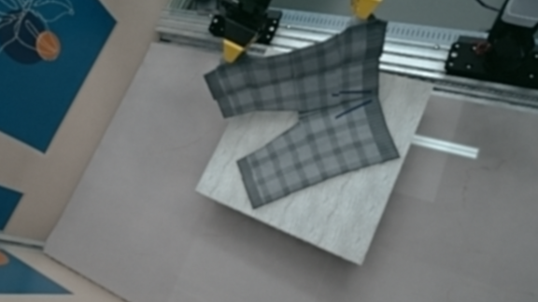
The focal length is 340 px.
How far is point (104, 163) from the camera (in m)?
0.953
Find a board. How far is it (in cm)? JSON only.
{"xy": [346, 212], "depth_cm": 62.3}
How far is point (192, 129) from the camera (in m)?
0.902
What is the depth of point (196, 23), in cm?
102.5
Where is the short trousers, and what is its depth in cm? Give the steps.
Pixel: (320, 82)
Opposite edges: (295, 49), (340, 175)
Span in pixels = sqrt((340 - 295)^2 + (175 - 49)^2) = 134 px
True span ≈ 24.9 cm
Depth = focal length * true span / span in pixels = 340 * 24.9 / 134 = 63.2 cm
